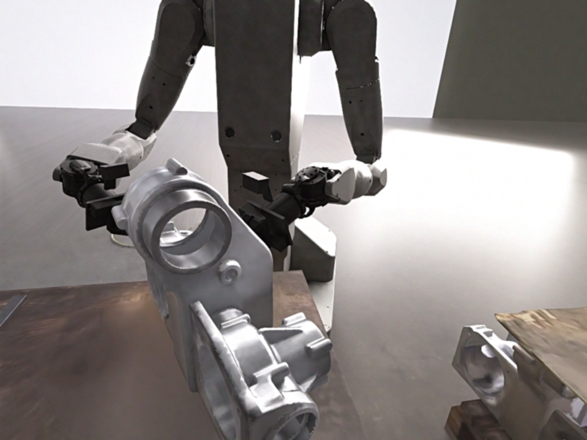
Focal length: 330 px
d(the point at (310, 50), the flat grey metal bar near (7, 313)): 86 cm
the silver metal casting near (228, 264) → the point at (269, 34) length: 55 cm
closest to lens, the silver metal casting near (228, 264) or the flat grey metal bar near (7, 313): the silver metal casting
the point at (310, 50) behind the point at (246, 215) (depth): 24 cm
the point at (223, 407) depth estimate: 45 cm
